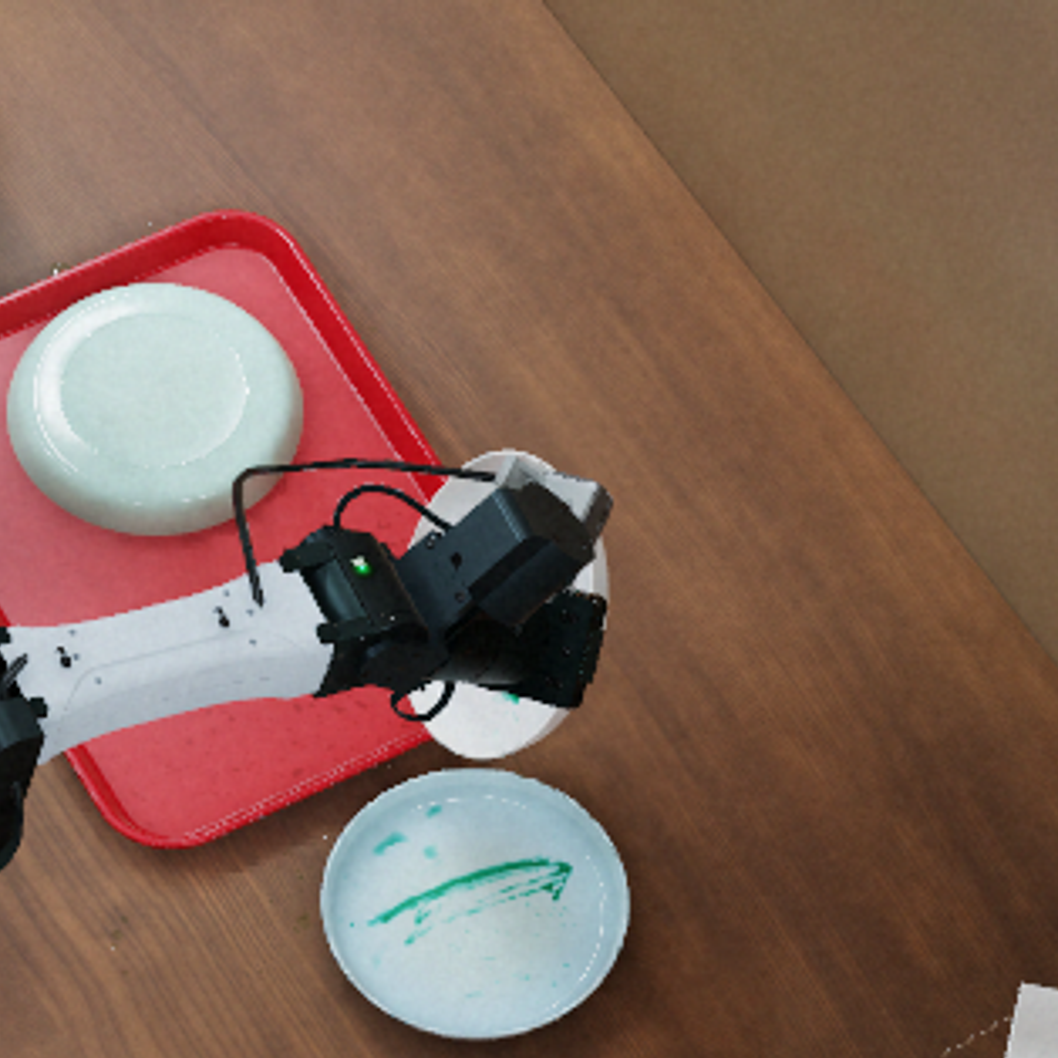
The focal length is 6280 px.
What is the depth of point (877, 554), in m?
3.977
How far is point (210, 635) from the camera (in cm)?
336.7
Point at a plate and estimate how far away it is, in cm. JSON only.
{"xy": [112, 385], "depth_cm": 393.4}
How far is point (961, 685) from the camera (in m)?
3.937
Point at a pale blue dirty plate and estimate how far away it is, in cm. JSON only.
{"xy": [439, 921], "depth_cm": 380.1}
